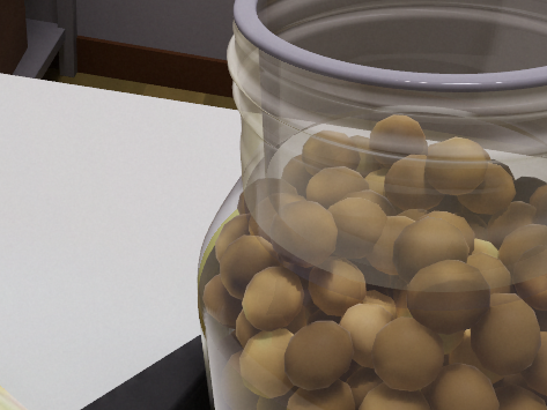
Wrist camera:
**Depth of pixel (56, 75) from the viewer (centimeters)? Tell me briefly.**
156.2cm from the camera.

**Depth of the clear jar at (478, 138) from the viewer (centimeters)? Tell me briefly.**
5.3cm from the camera.

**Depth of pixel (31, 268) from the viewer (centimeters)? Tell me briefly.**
19.1cm from the camera.

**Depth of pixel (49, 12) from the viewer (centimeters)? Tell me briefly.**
151.1cm from the camera.

